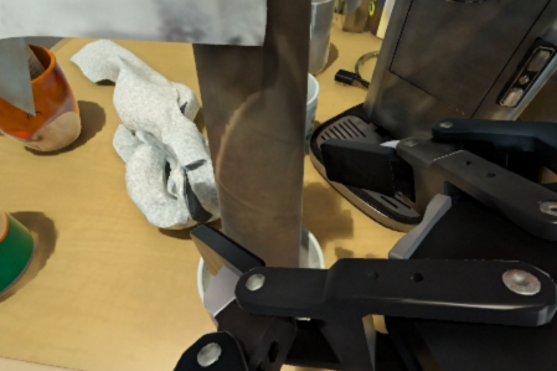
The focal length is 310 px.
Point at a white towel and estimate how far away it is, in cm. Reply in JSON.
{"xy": [161, 189], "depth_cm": 29.3}
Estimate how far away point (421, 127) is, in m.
0.34
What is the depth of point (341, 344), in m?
0.07
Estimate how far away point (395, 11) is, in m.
0.30
